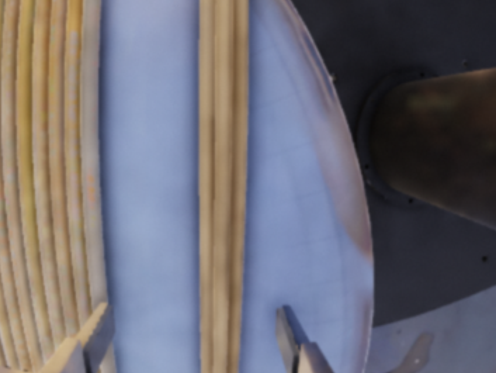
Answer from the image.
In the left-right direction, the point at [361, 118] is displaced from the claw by 21.0 centimeters to the right.
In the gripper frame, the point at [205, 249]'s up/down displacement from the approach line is 4.1 centimeters up.
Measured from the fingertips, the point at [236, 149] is 9.7 centimeters away.
